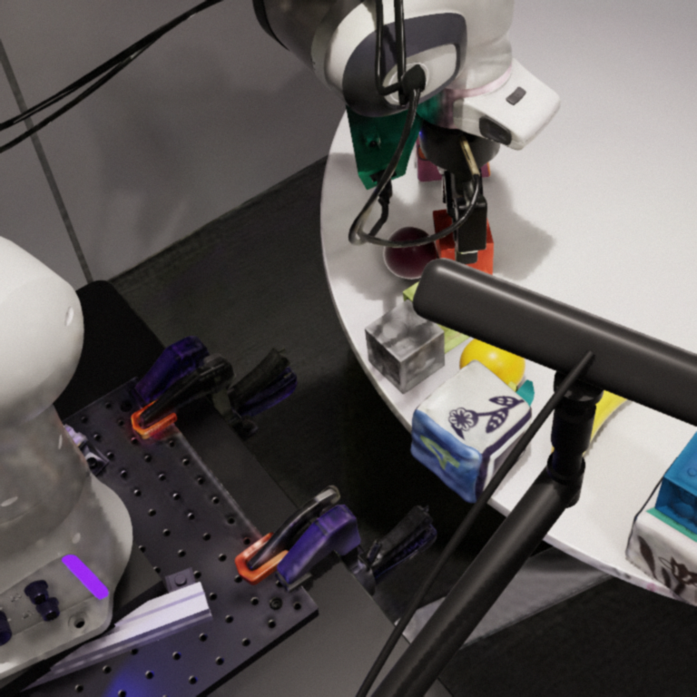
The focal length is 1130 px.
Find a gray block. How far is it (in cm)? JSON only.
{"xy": [397, 348], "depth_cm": 106.1}
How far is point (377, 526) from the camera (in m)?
1.834
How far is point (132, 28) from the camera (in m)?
1.848
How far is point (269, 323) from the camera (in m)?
2.100
